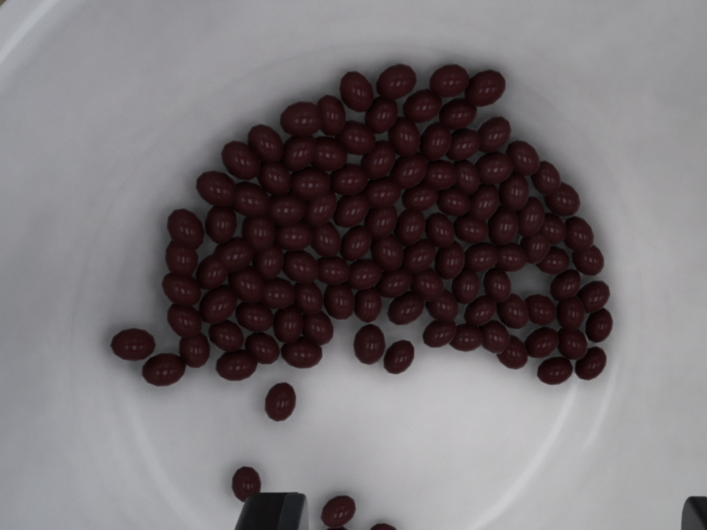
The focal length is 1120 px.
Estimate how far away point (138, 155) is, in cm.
16.9
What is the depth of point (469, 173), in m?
0.19
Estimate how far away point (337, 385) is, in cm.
19.8
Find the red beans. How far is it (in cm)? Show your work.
Location: (451, 113)
Opposite edges: (408, 65), (408, 188)
Apparent span = 188 - 65 = 123 px
Actual span ≈ 2.0 cm
Distance from the camera = focal length * actual span / apparent span = 1120 * 2.0 / 123 = 18.2 cm
